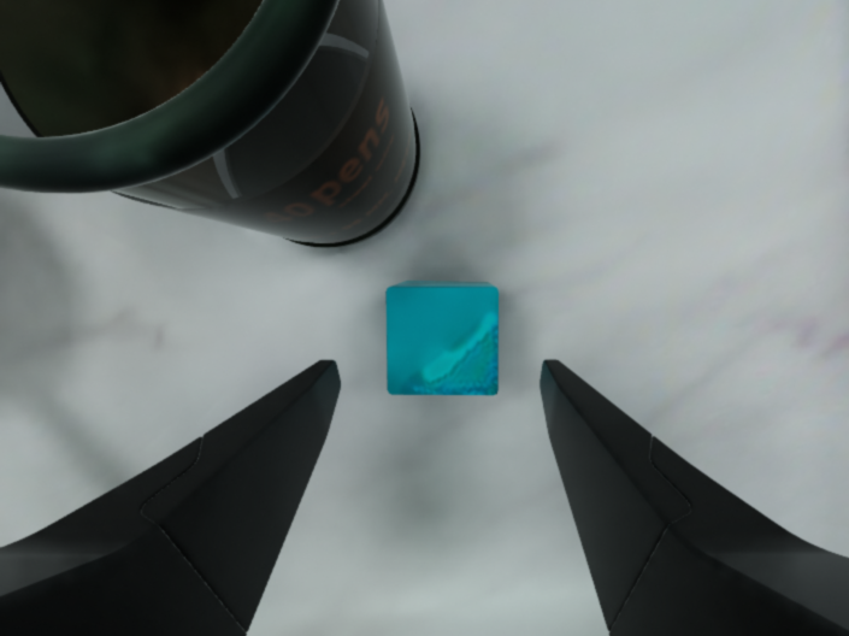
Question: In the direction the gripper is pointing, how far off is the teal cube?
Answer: approx. 0.6 inches

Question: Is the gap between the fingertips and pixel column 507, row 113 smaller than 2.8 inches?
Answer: no

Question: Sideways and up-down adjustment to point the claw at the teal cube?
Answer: 0.2 inches left; 0.1 inches up

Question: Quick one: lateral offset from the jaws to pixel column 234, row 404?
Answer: 3.9 inches left

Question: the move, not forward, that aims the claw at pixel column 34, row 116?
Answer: 3.5 inches left; 2.6 inches up

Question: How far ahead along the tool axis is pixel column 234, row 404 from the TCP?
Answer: approx. 1.4 inches

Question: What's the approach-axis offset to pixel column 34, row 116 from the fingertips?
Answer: approx. 0.3 inches

